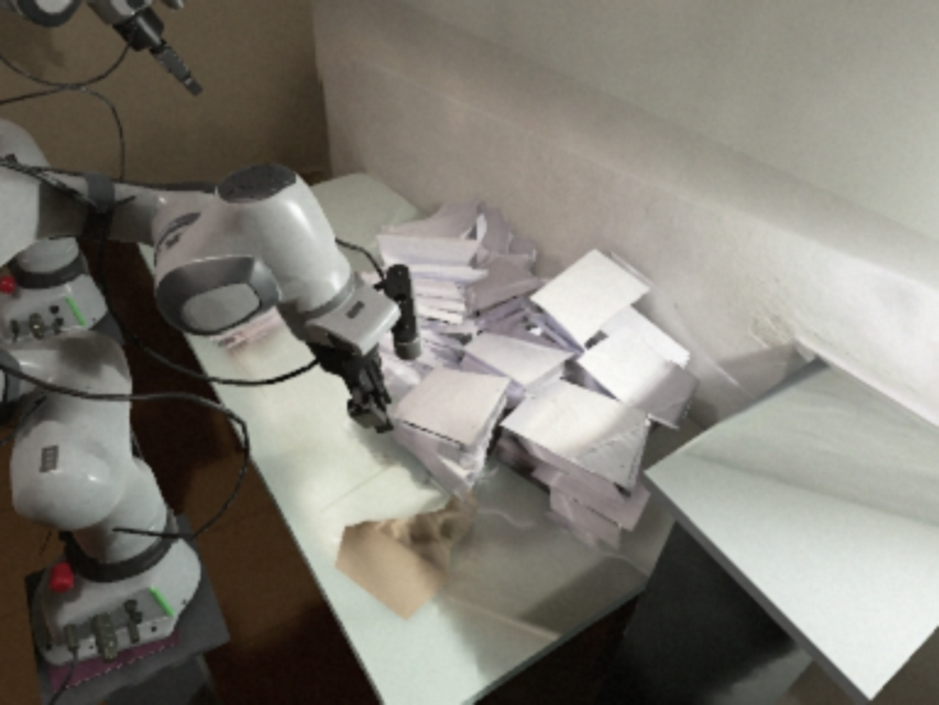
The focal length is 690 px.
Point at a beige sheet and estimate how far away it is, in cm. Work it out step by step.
Position in the image: (392, 556)
Opposite edges: (402, 518), (427, 600)
Size in pixels = √((427 − 402)² + (600 − 518)²) = 86 px
Actual size ≈ 13.3 cm
Distance = focal length × actual size / size in pixels = 690 × 13.3 / 86 = 106.7 cm
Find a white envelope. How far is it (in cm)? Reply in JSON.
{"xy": [590, 290], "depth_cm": 118.8}
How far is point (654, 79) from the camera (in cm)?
105.0
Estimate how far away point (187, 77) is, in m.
1.27
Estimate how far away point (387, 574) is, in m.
1.00
